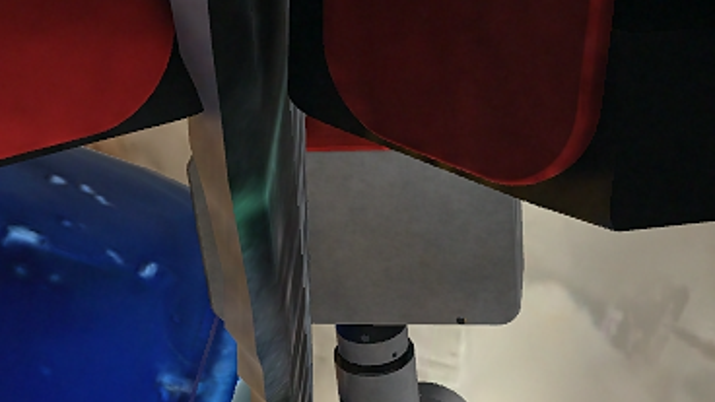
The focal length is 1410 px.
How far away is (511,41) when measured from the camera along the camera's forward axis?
0.12 m

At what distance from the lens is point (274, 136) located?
0.533 ft

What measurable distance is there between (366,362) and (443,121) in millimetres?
696

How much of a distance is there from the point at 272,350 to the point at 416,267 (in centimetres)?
56.7

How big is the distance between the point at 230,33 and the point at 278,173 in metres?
0.05

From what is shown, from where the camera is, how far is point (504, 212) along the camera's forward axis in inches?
29.42

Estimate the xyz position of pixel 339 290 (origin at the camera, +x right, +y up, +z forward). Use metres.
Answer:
(-0.010, -0.050, 0.788)

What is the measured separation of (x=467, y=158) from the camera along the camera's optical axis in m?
0.12

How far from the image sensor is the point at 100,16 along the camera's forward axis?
12.5 cm

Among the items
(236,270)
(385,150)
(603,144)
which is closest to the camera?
(603,144)

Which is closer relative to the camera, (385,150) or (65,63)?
(65,63)

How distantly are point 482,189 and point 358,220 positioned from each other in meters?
0.07

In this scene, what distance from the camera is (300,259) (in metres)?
0.22

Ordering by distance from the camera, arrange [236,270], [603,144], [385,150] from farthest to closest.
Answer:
[385,150] > [236,270] > [603,144]

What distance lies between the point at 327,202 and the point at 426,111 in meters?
0.63

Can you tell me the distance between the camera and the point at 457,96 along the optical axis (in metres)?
0.12

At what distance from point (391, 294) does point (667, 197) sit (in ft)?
2.19

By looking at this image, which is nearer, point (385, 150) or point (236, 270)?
point (236, 270)

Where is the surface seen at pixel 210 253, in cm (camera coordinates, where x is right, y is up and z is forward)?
(-8.2, -2.9, 78.7)

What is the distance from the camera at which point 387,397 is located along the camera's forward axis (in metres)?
0.82

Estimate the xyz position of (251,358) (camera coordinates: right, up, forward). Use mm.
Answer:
(-16, -23, 209)

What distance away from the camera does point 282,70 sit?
162 millimetres

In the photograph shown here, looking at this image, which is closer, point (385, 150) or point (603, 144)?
point (603, 144)
